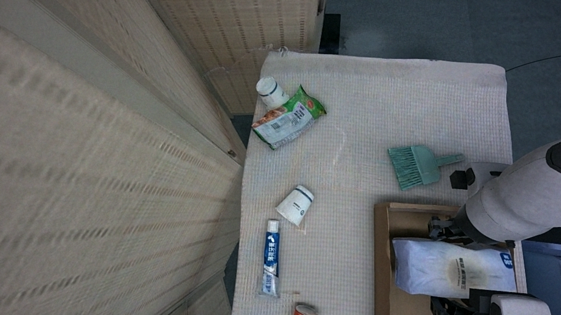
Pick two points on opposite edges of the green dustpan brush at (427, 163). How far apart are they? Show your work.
Actual size ≈ 10.4 cm
Edges: (423, 145), (433, 182)
Size in pixels = sqrt((433 - 423)^2 + (182 - 145)^2) = 38 px
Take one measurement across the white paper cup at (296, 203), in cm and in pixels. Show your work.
Actual size ≈ 6.1 cm
Edges: (287, 196), (306, 211)
Size in pixels = sqrt((306 - 287)^2 + (211 - 196)^2) = 24 px
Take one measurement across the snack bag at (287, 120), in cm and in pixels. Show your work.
Actual size ≈ 19.7 cm
Edges: (263, 141), (314, 98)
Size in pixels = sqrt((314 - 263)^2 + (141 - 98)^2) = 67 px
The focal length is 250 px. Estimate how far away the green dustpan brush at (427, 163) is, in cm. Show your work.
Depth = focal length * actual size / size in pixels = 250 * 10.4 / 38 = 68.4 cm
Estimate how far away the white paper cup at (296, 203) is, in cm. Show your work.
Depth = focal length * actual size / size in pixels = 250 * 6.1 / 24 = 63.5 cm
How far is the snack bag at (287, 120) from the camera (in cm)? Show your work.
Depth = focal length * actual size / size in pixels = 250 * 19.7 / 67 = 73.5 cm
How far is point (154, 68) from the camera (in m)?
0.371
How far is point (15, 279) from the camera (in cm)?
24.5
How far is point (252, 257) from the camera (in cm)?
66.3
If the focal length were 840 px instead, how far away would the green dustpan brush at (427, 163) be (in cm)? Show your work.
Depth = focal length * actual size / size in pixels = 840 * 10.4 / 38 = 229.9 cm
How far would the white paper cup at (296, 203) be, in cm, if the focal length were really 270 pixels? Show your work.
Depth = focal length * actual size / size in pixels = 270 * 6.1 / 24 = 68.6 cm
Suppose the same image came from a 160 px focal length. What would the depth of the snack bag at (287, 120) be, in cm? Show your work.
Depth = focal length * actual size / size in pixels = 160 * 19.7 / 67 = 47.0 cm
